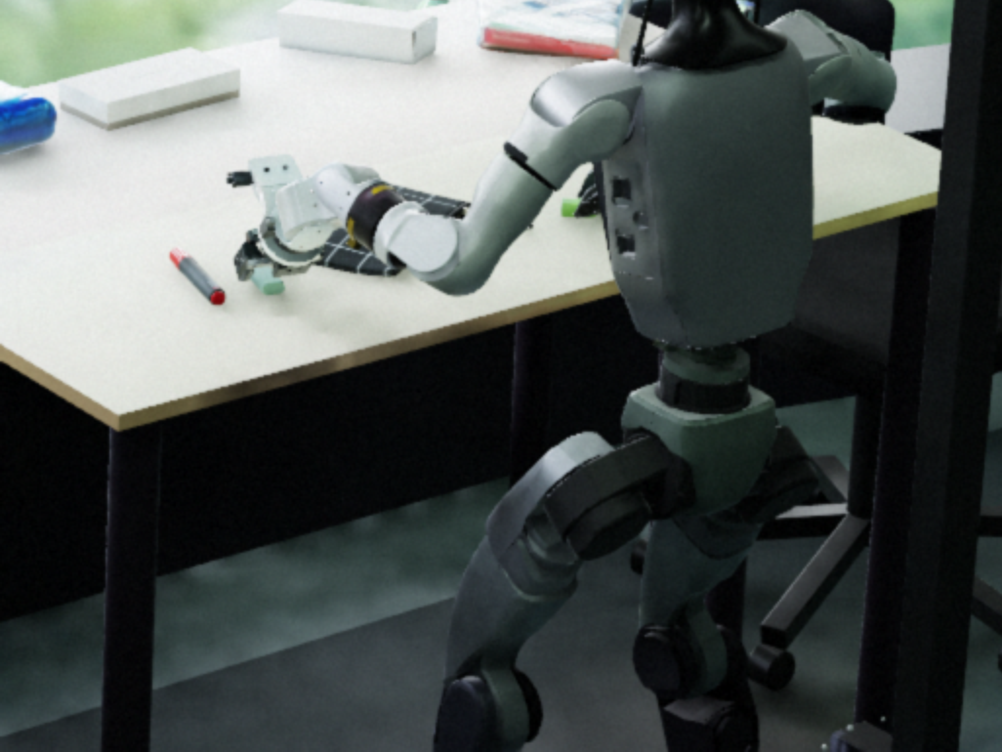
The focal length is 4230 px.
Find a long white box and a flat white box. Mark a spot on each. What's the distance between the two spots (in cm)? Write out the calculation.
Long white box: pixel (401, 47), depth ≈ 490.4 cm
Flat white box: pixel (96, 100), depth ≈ 466.0 cm
Gap across the image ≈ 33.1 cm
Depth gap = 490.4 − 466.0 = 24.4 cm
Straight-line distance = √(gap across the image² + depth gap²) = √(33.1² + 24.4²) = 41.1 cm
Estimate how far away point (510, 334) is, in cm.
564.5
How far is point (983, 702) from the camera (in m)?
5.195
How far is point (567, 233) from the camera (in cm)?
445.1
